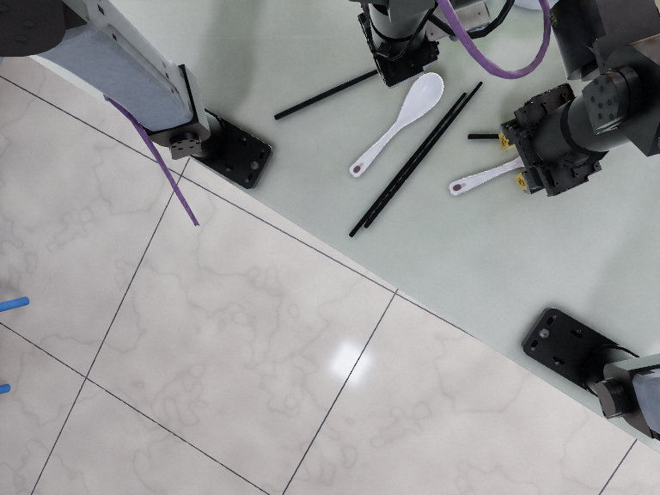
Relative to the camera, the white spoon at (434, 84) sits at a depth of 0.51 metres.
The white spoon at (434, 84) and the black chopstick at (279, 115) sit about 0.21 metres from each other.
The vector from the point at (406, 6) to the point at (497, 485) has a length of 1.36 metres.
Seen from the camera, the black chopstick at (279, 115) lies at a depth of 0.56 metres.
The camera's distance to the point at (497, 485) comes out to 1.22 metres.
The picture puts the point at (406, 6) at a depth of 0.30 metres.
